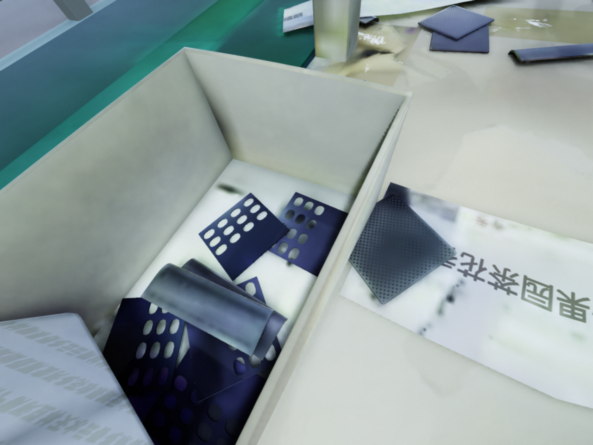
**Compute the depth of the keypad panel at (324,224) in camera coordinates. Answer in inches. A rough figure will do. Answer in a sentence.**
It's roughly 6 inches from the lens.

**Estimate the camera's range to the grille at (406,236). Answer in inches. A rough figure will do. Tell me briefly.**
About 5 inches.

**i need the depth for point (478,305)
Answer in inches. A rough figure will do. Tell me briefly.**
Somewhere near 5 inches.

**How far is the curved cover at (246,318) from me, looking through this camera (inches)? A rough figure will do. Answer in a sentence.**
The depth is 4 inches.

